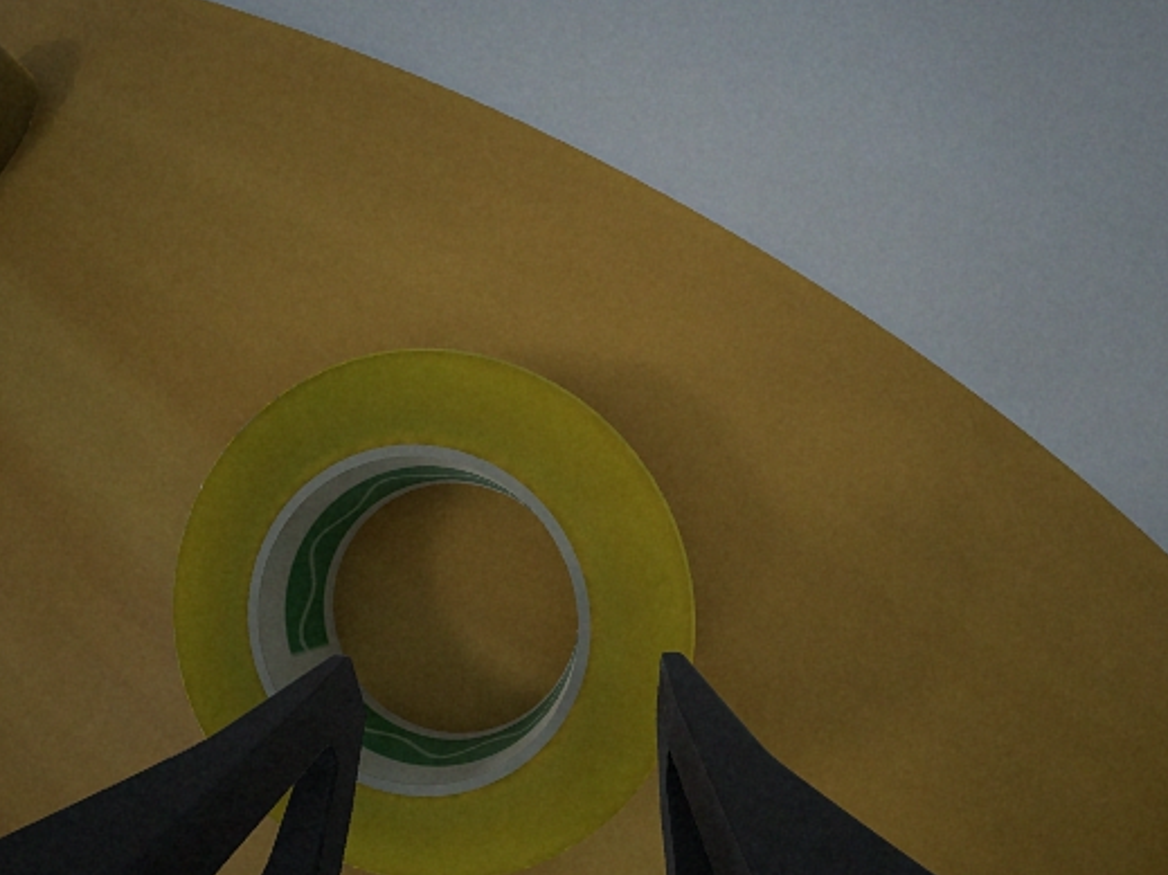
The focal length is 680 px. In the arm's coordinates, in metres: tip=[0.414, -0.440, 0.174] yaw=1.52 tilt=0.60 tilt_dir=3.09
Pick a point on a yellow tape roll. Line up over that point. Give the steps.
Yellow tape roll: pixel (412, 826)
Spot straight below the gripper: (541, 629)
Offset right in the image ≈ -0.027 m
Offset up in the image ≈ -0.044 m
Image right, in the arm's axes = (cos(yaw), sin(yaw)) = (cos(1.52), sin(1.52)) = (0.051, 0.999)
Image up, in the arm's axes = (-sin(yaw), cos(yaw)) = (-0.999, 0.051)
Move = offset right × image right + offset up × image up = -0.027 × (0.051, 0.999) + (-0.044) × (-0.999, 0.051) = (0.043, -0.029) m
Target = tip + move = (0.414, -0.440) + (0.043, -0.029) = (0.457, -0.469) m
Distance to move = √(0.043² + (-0.029)²) = 0.052 m
Already lined up (within 0.02 m)? 0.052 ≥ 0.02, so no
